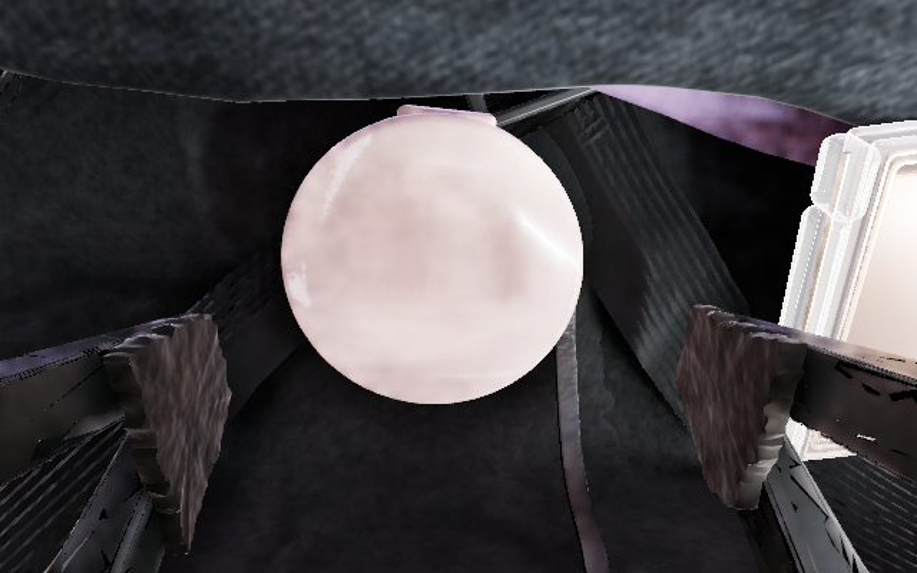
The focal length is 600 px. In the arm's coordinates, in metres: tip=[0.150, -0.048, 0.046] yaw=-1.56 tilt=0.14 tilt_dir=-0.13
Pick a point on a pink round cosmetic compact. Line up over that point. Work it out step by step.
Pink round cosmetic compact: pixel (457, 251)
Going straight down, the gripper lands at: (455, 304)
Offset right in the picture ≈ 0.001 m
Offset up in the picture ≈ 0.010 m
Picture right, in the arm's axes = (cos(yaw), sin(yaw)) = (cos(-1.56), sin(-1.56)) = (0.011, -1.000)
Picture up, in the arm's axes = (-sin(yaw), cos(yaw)) = (1.000, 0.011)
Move = offset right × picture right + offset up × picture up = 0.001 × (0.011, -1.000) + 0.010 × (1.000, 0.011) = (0.010, -0.001) m
New position = tip + move = (0.150, -0.048) + (0.010, -0.001) = (0.160, -0.049) m
Distance to move = √(0.010² + (-0.001)²) = 0.010 m
Lined up before the move (within 0.02 m)? 0.010 < 0.02, so yes
